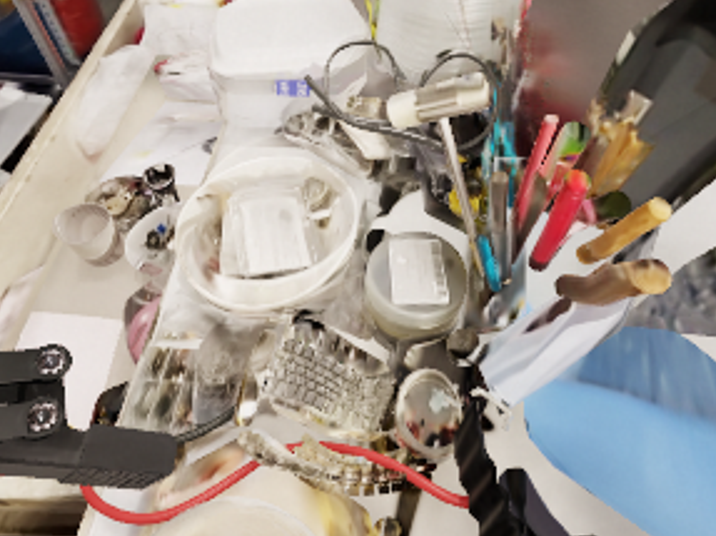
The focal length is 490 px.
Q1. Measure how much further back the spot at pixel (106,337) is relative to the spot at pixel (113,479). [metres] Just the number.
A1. 0.389

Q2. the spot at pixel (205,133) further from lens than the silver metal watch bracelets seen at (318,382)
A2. yep

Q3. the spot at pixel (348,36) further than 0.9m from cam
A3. nope

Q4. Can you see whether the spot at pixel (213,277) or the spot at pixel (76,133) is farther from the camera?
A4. spot at pixel (76,133)

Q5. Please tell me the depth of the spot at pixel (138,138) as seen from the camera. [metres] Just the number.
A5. 0.641

